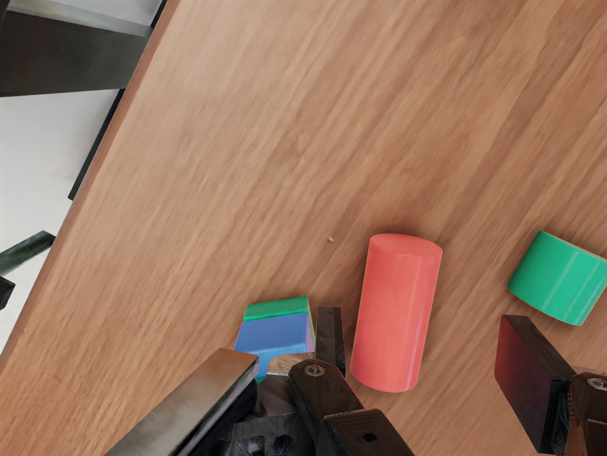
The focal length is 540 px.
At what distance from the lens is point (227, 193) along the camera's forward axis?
0.24 metres

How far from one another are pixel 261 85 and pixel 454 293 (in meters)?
0.12

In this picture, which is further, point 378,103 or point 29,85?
point 29,85

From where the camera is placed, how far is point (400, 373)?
0.22 metres

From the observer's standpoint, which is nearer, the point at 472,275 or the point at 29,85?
the point at 472,275

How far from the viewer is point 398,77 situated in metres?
0.22

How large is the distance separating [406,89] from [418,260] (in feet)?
0.23

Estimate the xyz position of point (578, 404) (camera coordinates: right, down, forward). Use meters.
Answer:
(0.056, 0.036, 0.111)

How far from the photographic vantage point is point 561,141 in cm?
22.5

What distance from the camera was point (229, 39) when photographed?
0.720 ft

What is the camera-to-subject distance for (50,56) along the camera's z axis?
0.52m

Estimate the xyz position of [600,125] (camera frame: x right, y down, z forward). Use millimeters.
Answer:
(123, -42, 223)

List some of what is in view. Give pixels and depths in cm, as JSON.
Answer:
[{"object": "red round rod", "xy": [401, 316], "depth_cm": 21.6}, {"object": "green half round block", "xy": [544, 272], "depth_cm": 22.7}, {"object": "green bar", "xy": [291, 304], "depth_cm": 23.9}]

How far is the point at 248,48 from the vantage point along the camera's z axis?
8.67 inches

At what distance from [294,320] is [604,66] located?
6.39 inches

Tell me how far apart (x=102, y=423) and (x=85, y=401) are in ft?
0.05

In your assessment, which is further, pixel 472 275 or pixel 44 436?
pixel 44 436

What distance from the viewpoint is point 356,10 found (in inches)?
8.46
